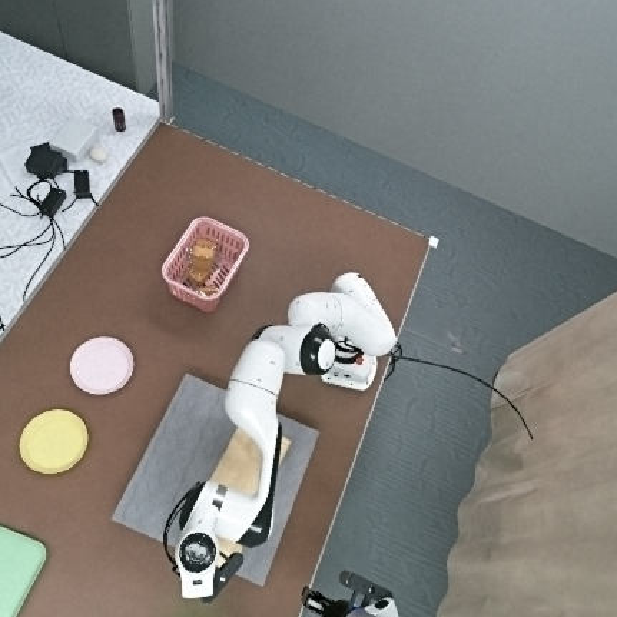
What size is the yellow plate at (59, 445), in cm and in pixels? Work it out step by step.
Actual span ≈ 18.7 cm
Edges: (20, 441), (87, 441)
Span in the image = 87 − 20 = 67 px
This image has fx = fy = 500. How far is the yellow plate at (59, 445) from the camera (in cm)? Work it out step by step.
Distance from the camera = focal length × actual span ÷ span in the image = 500 × 18.7 ÷ 67 = 139.6 cm
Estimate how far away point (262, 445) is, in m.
1.034
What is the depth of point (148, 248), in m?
1.784
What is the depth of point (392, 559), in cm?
223.1
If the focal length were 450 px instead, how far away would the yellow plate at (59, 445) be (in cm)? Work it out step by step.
Distance from the camera = focal length × actual span ÷ span in the image = 450 × 18.7 ÷ 67 = 125.6 cm
